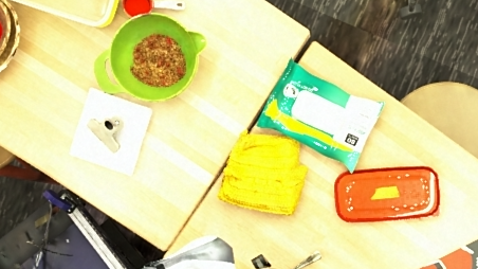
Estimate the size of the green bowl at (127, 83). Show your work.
Physical size ≈ 19.5 cm
Edges: (110, 44), (195, 75)
Size in pixels = sqrt((195 - 110)^2 + (75 - 44)^2) = 90 px
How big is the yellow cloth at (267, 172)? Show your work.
Physical size ≈ 17.9 cm
Edges: (227, 161), (305, 182)
Size in pixels = sqrt((305 - 227)^2 + (182 - 161)^2) = 81 px
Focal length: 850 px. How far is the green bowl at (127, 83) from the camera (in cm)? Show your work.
Depth = focal length * physical size / size in pixels = 850 * 19.5 / 90 = 184.2 cm
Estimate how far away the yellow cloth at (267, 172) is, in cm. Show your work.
Depth = focal length * physical size / size in pixels = 850 * 17.9 / 81 = 187.8 cm
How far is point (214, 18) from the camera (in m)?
1.89
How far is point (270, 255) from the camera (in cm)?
192.2
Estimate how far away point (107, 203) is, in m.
1.91
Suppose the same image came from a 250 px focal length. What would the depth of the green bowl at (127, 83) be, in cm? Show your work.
Depth = focal length * physical size / size in pixels = 250 * 19.5 / 90 = 54.2 cm
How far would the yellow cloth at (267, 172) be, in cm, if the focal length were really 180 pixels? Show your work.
Depth = focal length * physical size / size in pixels = 180 * 17.9 / 81 = 39.8 cm
